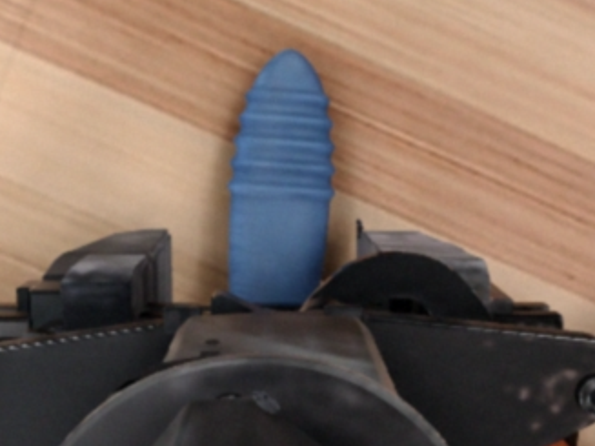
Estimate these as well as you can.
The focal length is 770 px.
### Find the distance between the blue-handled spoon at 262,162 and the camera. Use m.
0.166 m

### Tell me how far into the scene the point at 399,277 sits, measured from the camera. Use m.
0.113 m

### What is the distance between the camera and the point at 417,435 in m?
0.062 m

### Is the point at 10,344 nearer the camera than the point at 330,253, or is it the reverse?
The point at 10,344

